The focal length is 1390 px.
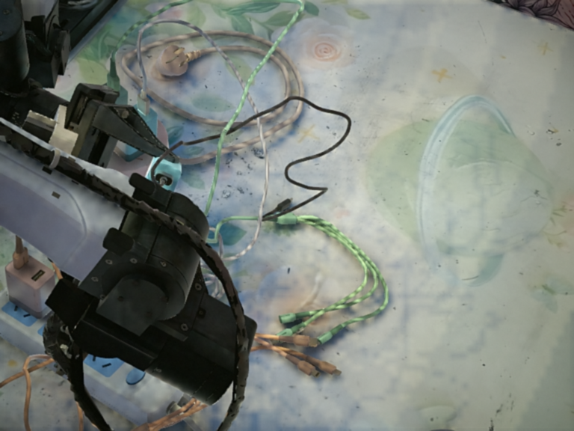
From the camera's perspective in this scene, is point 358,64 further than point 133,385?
Yes

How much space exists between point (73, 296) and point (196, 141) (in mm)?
261

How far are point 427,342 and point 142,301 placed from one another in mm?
437

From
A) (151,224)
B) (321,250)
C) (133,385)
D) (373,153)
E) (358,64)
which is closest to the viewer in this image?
(151,224)

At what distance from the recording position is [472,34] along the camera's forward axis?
5.249 ft

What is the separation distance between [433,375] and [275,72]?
42.9 centimetres

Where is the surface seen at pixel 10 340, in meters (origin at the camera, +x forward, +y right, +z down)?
(1.244, -0.248, 0.112)

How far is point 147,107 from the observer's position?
1350 millimetres

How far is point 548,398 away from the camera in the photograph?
125.4 cm

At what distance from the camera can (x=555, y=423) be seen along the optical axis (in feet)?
4.05

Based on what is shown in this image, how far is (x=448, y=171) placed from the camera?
1443mm

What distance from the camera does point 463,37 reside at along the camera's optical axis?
1.59m

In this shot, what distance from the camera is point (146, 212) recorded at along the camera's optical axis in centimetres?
90.6

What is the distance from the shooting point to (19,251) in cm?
119.8

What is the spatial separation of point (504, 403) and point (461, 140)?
0.34 meters

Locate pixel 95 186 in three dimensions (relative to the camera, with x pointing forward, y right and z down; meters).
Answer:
(0.899, -0.124, -0.019)

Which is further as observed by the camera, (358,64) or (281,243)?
(358,64)
